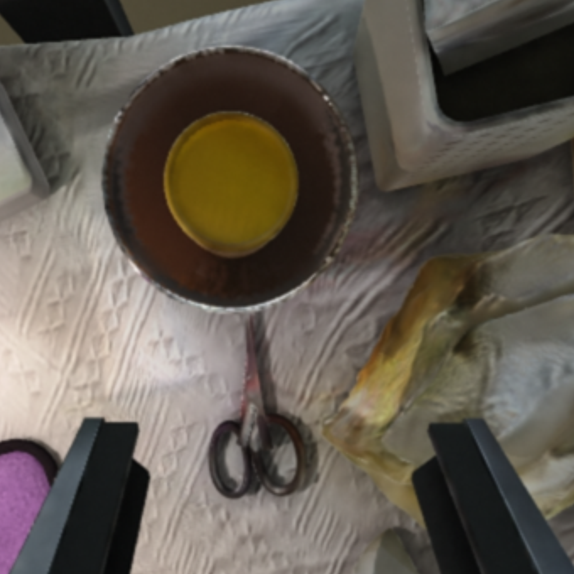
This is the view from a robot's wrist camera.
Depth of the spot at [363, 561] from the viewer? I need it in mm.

Roughly 254 mm.

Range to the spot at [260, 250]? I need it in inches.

Roughly 10.6 in.

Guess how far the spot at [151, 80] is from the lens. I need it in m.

Roughly 0.215 m.

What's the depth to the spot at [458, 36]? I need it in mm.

Roughly 164 mm.

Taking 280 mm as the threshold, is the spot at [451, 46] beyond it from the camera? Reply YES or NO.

NO.

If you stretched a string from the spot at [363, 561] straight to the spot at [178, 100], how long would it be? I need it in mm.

Roughly 268 mm.

